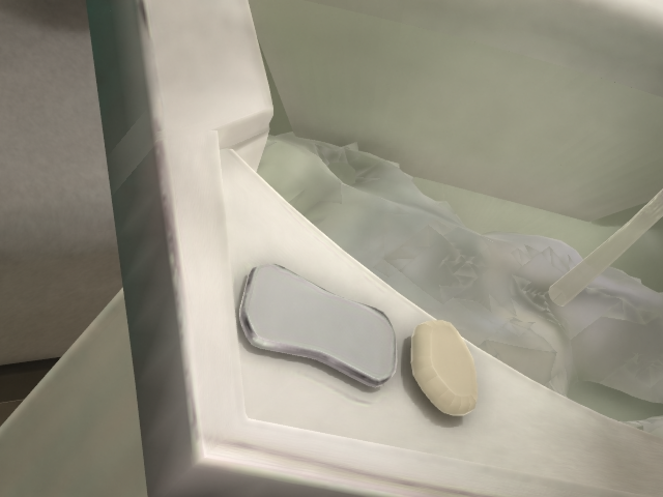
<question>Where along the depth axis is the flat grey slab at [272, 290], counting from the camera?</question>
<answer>~1087 mm</answer>
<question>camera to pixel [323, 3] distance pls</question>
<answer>~1356 mm</answer>
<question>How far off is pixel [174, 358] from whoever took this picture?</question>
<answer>~1038 mm</answer>
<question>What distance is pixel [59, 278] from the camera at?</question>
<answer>~1866 mm</answer>
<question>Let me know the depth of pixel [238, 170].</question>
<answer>~1120 mm</answer>
